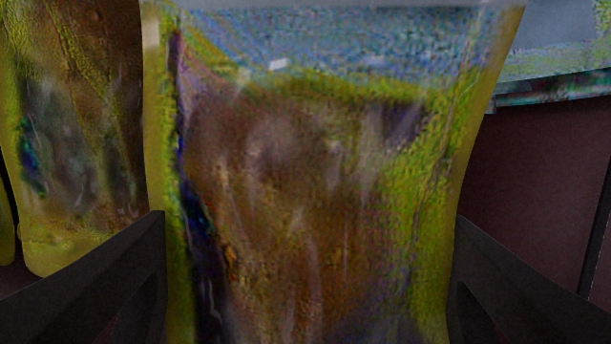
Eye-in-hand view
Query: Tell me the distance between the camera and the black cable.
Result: 175 mm
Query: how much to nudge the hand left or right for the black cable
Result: Right 97 mm
